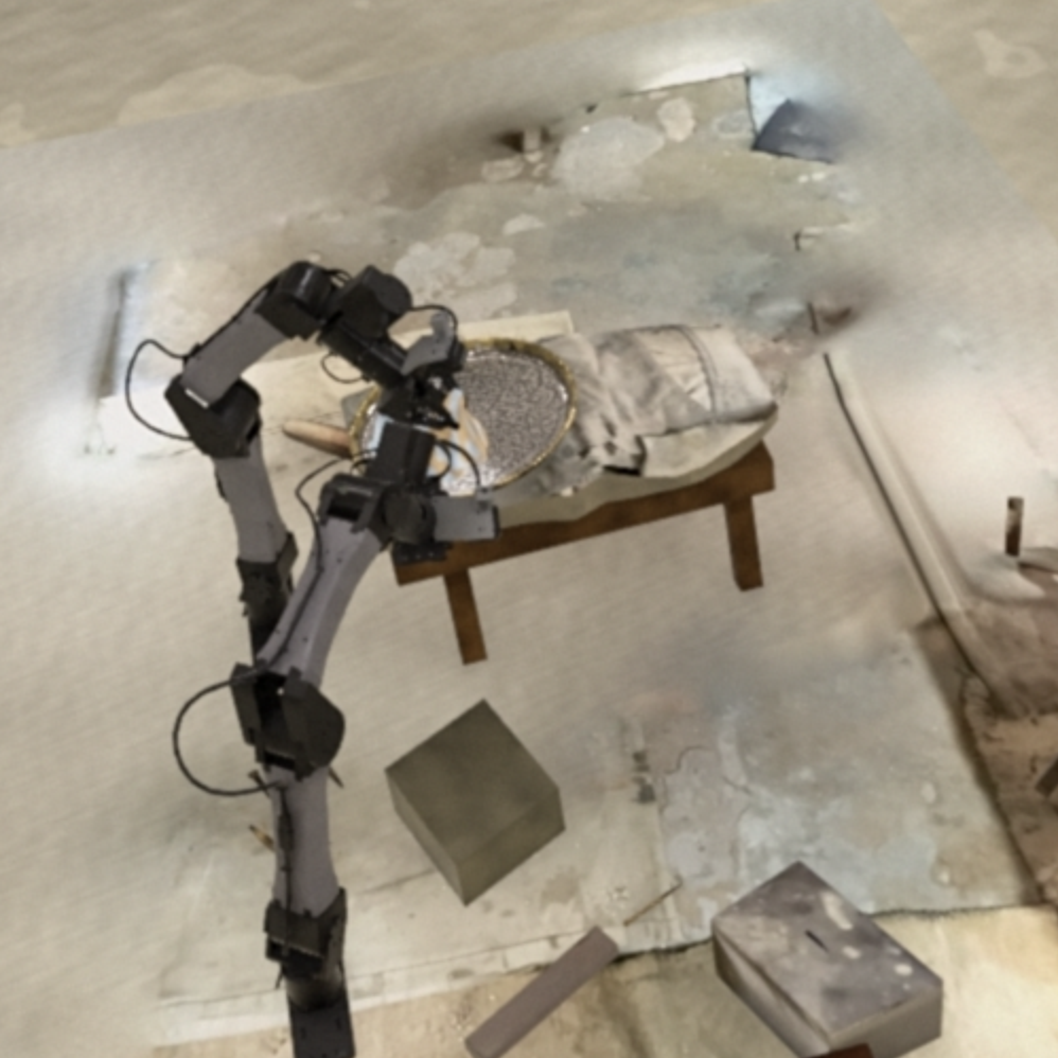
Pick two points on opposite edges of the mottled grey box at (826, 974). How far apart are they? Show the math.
Physical size ≈ 23.9 cm
Opposite edges: (746, 895), (905, 1053)
Size in the image = √((905 − 746)² + (1053 − 895)²) = 224 px
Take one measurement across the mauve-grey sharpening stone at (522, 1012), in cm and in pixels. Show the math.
Physical size ≈ 20.8 cm
Opposite edges: (473, 1056), (609, 937)
Size in the image = √((609 − 473)² + (1056 − 937)²) = 181 px
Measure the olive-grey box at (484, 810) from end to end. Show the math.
Physical size ≈ 19.7 cm
Opposite edges: (430, 736), (523, 862)
Size in the image = √((523 − 430)² + (862 − 736)²) = 157 px
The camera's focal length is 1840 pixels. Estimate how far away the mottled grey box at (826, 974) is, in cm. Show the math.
Distance from the camera = focal length × physical size / size in the image = 1840 × 23.9 / 224 = 196.3 cm
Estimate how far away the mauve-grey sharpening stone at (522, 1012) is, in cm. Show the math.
Distance from the camera = focal length × physical size / size in the image = 1840 × 20.8 / 181 = 211.4 cm
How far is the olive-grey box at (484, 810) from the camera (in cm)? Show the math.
Distance from the camera = focal length × physical size / size in the image = 1840 × 19.7 / 157 = 230.9 cm
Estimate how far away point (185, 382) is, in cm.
230.5
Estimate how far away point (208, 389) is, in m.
2.306
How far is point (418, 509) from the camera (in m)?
2.104
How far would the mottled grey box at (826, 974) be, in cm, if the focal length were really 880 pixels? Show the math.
Distance from the camera = focal length × physical size / size in the image = 880 × 23.9 / 224 = 93.9 cm
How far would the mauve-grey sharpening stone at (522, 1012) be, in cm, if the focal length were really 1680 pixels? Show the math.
Distance from the camera = focal length × physical size / size in the image = 1680 × 20.8 / 181 = 193.1 cm
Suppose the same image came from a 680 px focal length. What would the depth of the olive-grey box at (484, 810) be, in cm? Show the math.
Distance from the camera = focal length × physical size / size in the image = 680 × 19.7 / 157 = 85.3 cm
